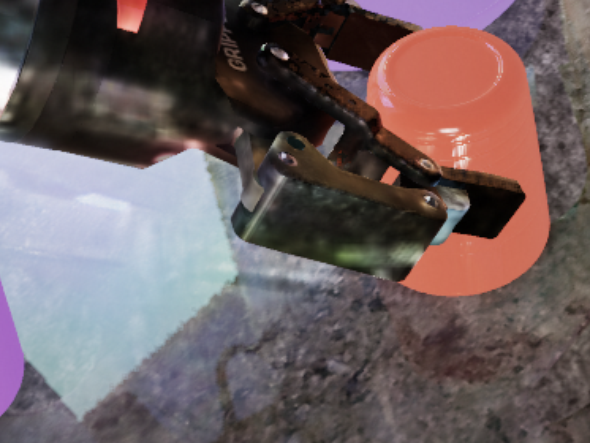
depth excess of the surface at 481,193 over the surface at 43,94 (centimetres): 5.8
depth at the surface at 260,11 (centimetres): 37.1
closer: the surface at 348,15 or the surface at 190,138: surface at 190,138
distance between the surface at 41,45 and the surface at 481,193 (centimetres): 14.8
